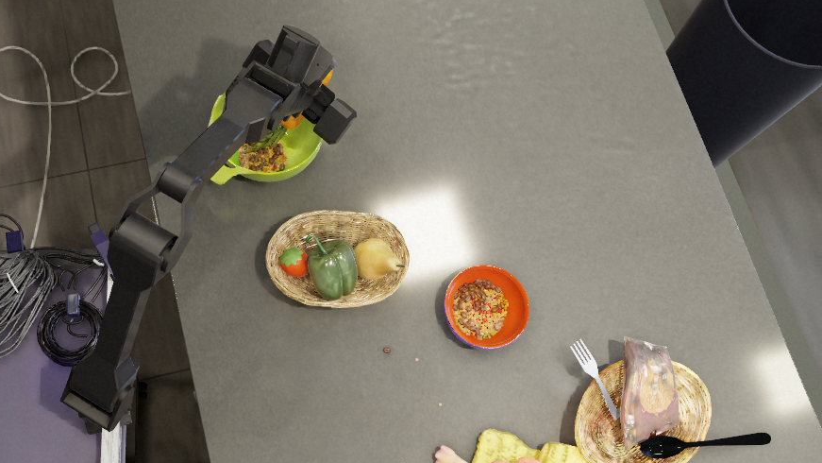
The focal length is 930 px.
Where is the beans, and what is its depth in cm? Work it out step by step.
Pixel: (483, 285)
Opposite edges: (469, 335), (489, 279)
Size in the image = √((489 − 469)² + (335 − 279)²) = 59 px
Real size ≈ 9.8 cm
Depth = focal length × real size ÷ size in the image = 930 × 9.8 ÷ 59 = 154.5 cm
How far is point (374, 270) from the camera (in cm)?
144.7
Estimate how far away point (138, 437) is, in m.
2.293
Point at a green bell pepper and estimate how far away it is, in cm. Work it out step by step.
Pixel: (341, 274)
Opposite edges: (331, 240), (333, 300)
Size in the image = √((333 − 331)² + (300 − 240)²) = 60 px
Real size ≈ 9.6 cm
Depth = focal length × real size ÷ size in the image = 930 × 9.6 ÷ 60 = 148.8 cm
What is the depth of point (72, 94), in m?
2.601
